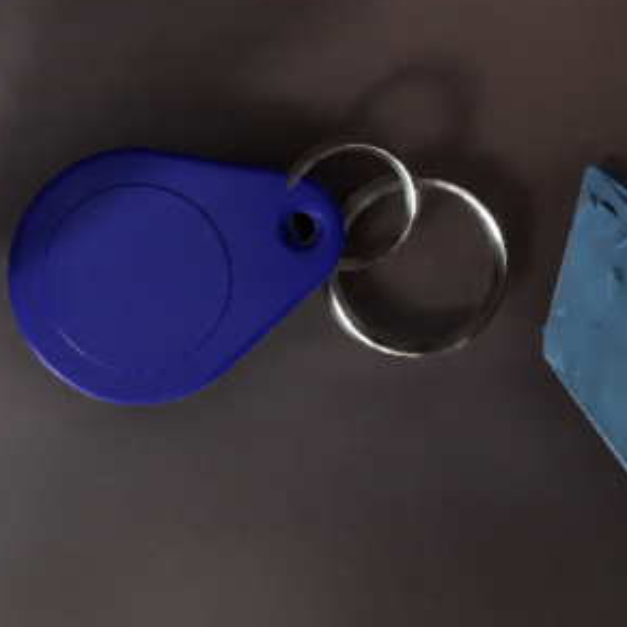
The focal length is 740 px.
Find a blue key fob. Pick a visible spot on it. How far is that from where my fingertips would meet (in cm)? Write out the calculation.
Where the fingertips would meet: pixel (222, 264), depth ≈ 7.8 cm
Blue key fob: pixel (143, 272), depth ≈ 8.5 cm
Ahead = object depth - fingertip depth = 8.5 - 7.8 = 0.7 cm
Right of the fingertips ≈ -0.9 cm
Down from the fingertips ≈ 0.1 cm
Straight-line distance = sqrt(ahead^2 + right^2 + down^2) = sqrt(0.7^2 + (-0.9)^2 + 0.1^2) = 1.1 cm
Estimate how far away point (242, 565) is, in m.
0.095
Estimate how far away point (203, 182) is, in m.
0.085
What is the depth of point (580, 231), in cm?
7.4
